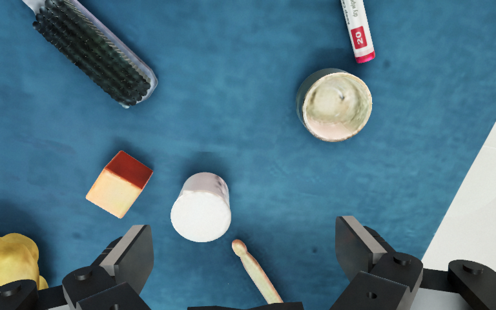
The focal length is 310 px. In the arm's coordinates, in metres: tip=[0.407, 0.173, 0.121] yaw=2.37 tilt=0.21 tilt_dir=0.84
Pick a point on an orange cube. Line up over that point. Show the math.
Orange cube: pixel (127, 179)
Where the gripper would land: (240, 130)
Gap right in the image ≈ -0.102 m
Gap up in the image ≈ -0.030 m
Image right, in the arm's axes = (cos(yaw), sin(yaw)) = (cos(2.37), sin(2.37)) = (-0.717, 0.697)
Image up, in the arm's axes = (-sin(yaw), cos(yaw)) = (-0.697, -0.717)
Move = gap right * image right + gap up * image up = -0.102 * (-0.717, 0.697) + (-0.030) * (-0.697, -0.717) = (0.094, -0.050) m
Target = tip + move = (0.407, 0.173) + (0.094, -0.050) = (0.501, 0.123) m
Length of the move = sqrt(0.094^2 + (-0.050)^2) = 0.106 m
Already lined up (within 0.02 m)? 0.106 >= 0.02, so no
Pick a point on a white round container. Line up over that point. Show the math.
White round container: pixel (201, 183)
Where the gripper would land: (240, 130)
Gap right in the image ≈ -0.037 m
Gap up in the image ≈ -0.042 m
Image right, in the arm's axes = (cos(yaw), sin(yaw)) = (cos(2.37), sin(2.37)) = (-0.717, 0.697)
Image up, in the arm's axes = (-sin(yaw), cos(yaw)) = (-0.697, -0.717)
Move = gap right * image right + gap up * image up = -0.037 * (-0.717, 0.697) + (-0.042) * (-0.697, -0.717) = (0.056, 0.004) m
Target = tip + move = (0.407, 0.173) + (0.056, 0.004) = (0.463, 0.177) m
Length of the move = sqrt(0.056^2 + 0.004^2) = 0.056 m
Already lined up (within 0.02 m)? 0.056 >= 0.02, so no
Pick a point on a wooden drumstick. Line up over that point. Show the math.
Wooden drumstick: pixel (241, 252)
Where the gripper would land: (240, 130)
Gap right in the image ≈ -0.003 m
Gap up in the image ≈ -0.137 m
Image right, in the arm's axes = (cos(yaw), sin(yaw)) = (cos(2.37), sin(2.37)) = (-0.717, 0.697)
Image up, in the arm's axes = (-sin(yaw), cos(yaw)) = (-0.697, -0.717)
Move = gap right * image right + gap up * image up = -0.003 * (-0.717, 0.697) + (-0.137) * (-0.697, -0.717) = (0.098, 0.096) m
Target = tip + move = (0.407, 0.173) + (0.098, 0.096) = (0.505, 0.269) m
Length of the move = sqrt(0.098^2 + 0.096^2) = 0.137 m
Already lined up (within 0.02 m)? 0.137 >= 0.02, so no
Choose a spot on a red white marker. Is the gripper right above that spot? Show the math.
Red white marker: pixel (364, 48)
Where the gripper would land: (240, 130)
Gap right in the image ≈ 0.108 m
Gap up in the image ≈ 0.073 m
Image right, in the arm's axes = (cos(yaw), sin(yaw)) = (cos(2.37), sin(2.37)) = (-0.717, 0.697)
Image up, in the arm's axes = (-sin(yaw), cos(yaw)) = (-0.697, -0.717)
Move = gap right * image right + gap up * image up = 0.108 * (-0.717, 0.697) + 0.073 * (-0.697, -0.717) = (-0.128, 0.023) m
Target = tip + move = (0.407, 0.173) + (-0.128, 0.023) = (0.279, 0.196) m
Length of the move = sqrt((-0.128)^2 + 0.023^2) = 0.130 m
Lined up (within 0.02 m)? 0.130 >= 0.02, so no
